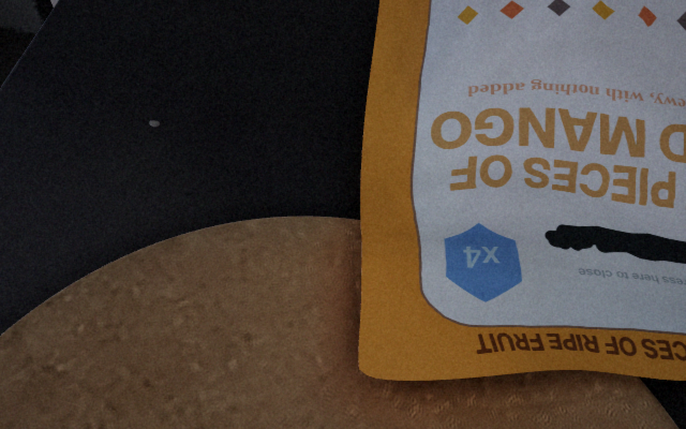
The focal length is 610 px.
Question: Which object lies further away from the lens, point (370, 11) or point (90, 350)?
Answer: point (370, 11)

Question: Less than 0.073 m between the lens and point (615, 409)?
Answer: No.

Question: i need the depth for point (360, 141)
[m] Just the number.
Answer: 0.186

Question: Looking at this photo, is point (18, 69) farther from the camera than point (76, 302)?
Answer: Yes.

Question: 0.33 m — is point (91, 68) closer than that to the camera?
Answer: Yes.

